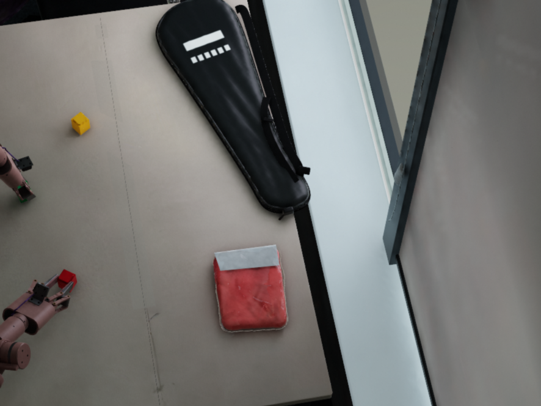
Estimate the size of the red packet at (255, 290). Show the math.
True span ≈ 15.9 cm
Edge pixels: (216, 295), (284, 288)
Span in pixels = √((284 - 216)² + (295 - 288)²) = 68 px
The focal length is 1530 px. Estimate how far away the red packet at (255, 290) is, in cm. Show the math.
Depth = focal length × true span / span in pixels = 1530 × 15.9 / 68 = 357.8 cm
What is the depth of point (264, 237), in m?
3.69
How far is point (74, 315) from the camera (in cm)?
356.4
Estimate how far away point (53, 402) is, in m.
3.46
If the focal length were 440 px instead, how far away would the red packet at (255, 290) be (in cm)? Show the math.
Depth = focal length × true span / span in pixels = 440 × 15.9 / 68 = 102.9 cm
